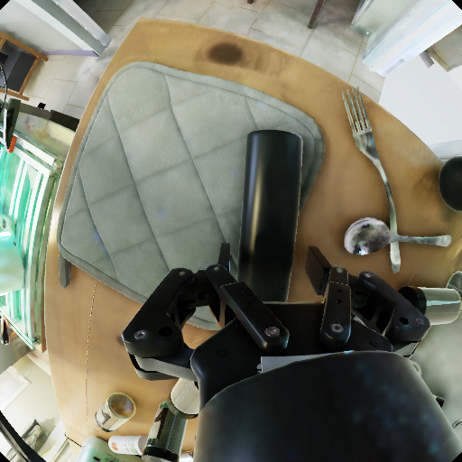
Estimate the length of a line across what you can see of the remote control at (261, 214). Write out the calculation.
True span ≈ 4.1 cm
Edge pixels: (241, 213), (297, 217)
Span in pixels = sqrt((297 - 241)^2 + (217 - 213)^2) = 56 px
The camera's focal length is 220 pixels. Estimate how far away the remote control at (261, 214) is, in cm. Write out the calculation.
Depth = focal length * true span / span in pixels = 220 * 4.1 / 56 = 16.1 cm
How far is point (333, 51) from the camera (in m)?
0.866
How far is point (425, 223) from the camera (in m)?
0.175
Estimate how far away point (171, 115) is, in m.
0.160
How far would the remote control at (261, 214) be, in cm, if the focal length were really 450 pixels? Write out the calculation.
Depth = focal length * true span / span in pixels = 450 * 4.1 / 56 = 32.9 cm
